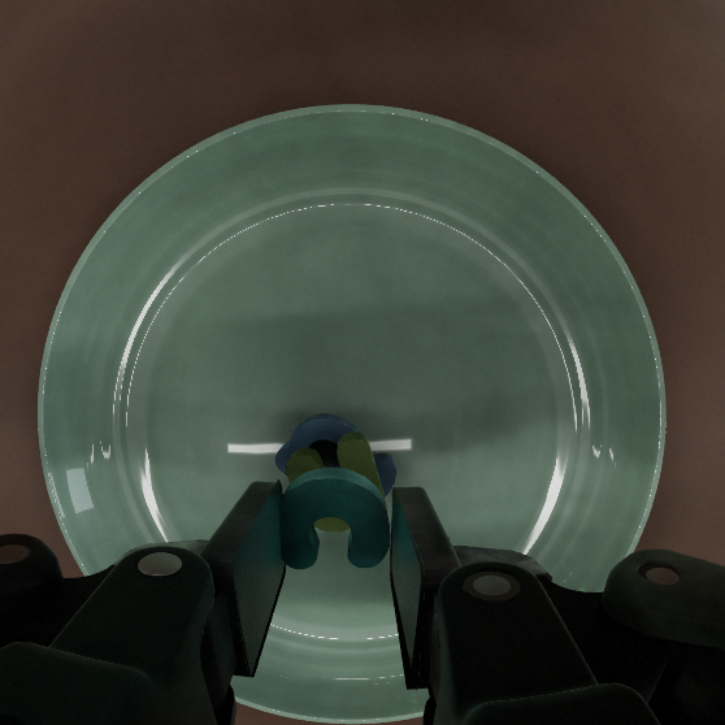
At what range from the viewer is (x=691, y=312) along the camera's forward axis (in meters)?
0.14

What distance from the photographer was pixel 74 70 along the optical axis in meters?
0.13

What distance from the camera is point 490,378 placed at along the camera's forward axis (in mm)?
128

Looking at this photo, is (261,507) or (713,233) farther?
(713,233)

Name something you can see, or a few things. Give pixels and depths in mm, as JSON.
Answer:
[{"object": "blue letter", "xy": [320, 429], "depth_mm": 118}]

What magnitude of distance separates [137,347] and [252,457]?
0.176 feet

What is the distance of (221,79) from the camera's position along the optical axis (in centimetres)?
12.9

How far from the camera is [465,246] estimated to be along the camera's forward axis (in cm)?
12.7

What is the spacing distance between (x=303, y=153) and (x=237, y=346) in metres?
0.06

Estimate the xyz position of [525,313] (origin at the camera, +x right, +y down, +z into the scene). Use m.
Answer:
(0.053, -0.016, 0.128)

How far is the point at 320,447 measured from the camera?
126mm

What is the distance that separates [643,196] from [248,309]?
15.9 centimetres

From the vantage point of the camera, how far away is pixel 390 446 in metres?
0.13

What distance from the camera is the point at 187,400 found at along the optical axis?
0.415 ft

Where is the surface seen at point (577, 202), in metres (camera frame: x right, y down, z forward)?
(0.062, -0.046, 0.103)

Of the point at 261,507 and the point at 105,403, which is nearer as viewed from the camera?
the point at 261,507

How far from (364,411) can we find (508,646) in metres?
0.10
